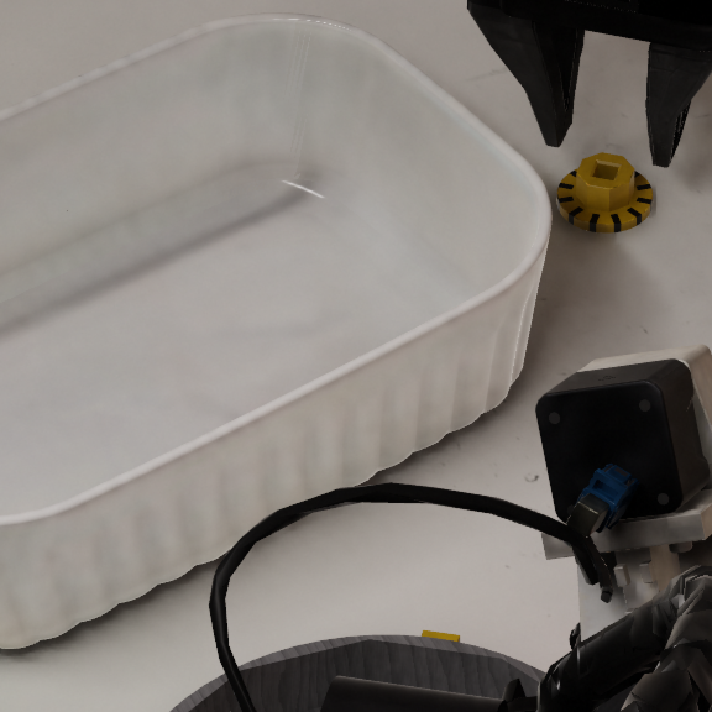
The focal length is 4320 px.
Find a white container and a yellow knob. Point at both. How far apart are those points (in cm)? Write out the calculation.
White container: pixel (152, 284), depth ≈ 140.3 cm
Yellow knob: pixel (598, 200), depth ≈ 142.7 cm
Difference in the image plane ≈ 14.8 cm
Depth difference = 142.7 - 140.3 = 2.4 cm
Total distance = √(difference in the image plane² + depth difference²) = √(14.8² + 2.4²) = 15.0 cm
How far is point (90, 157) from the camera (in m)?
1.393
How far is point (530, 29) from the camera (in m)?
1.365
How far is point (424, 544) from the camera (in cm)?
131.9
